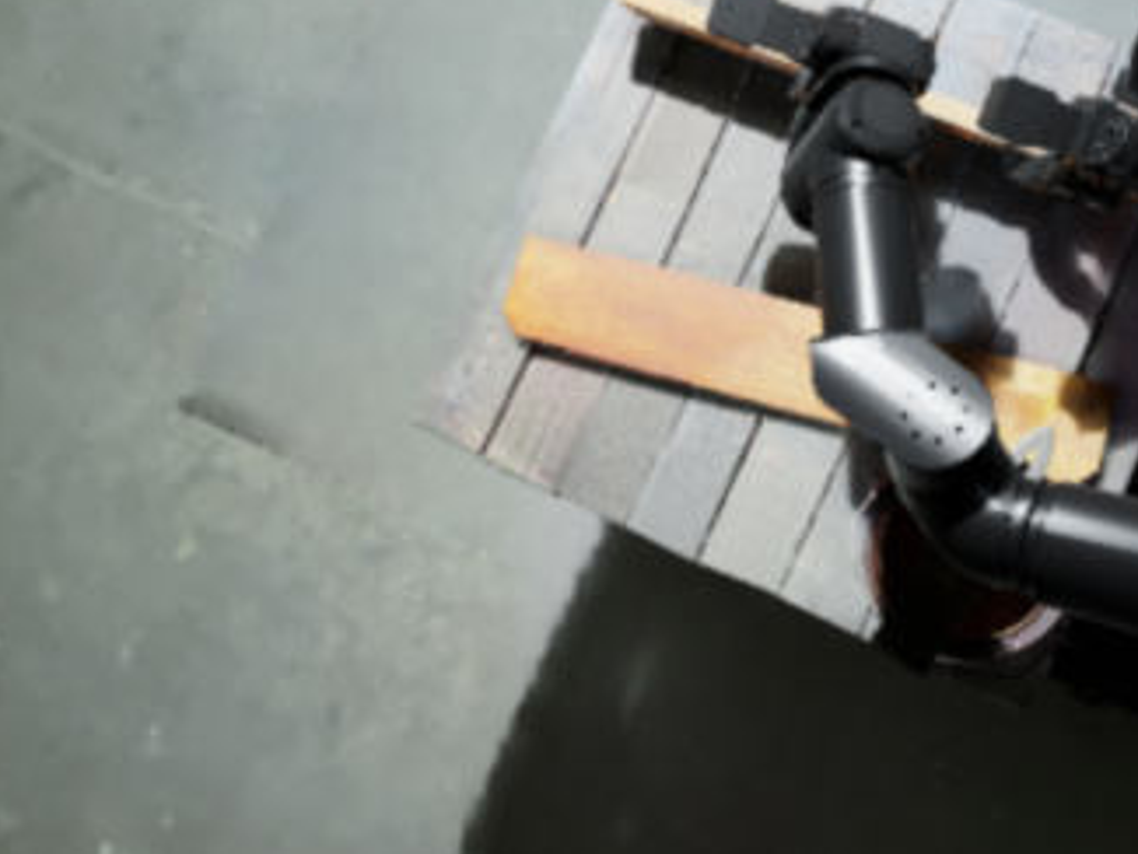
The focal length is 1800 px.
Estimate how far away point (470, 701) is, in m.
2.497
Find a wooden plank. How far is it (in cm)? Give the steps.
Location: (639, 320)
Edge pixels: (676, 380), (704, 280)
Span in pixels = √((704 - 676)² + (380 - 280)²) = 104 px
Actual span ≈ 9.9 cm
Distance from the camera = focal length × actual span / span in pixels = 1800 × 9.9 / 104 = 171.3 cm
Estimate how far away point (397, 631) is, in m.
2.537
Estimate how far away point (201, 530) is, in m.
2.620
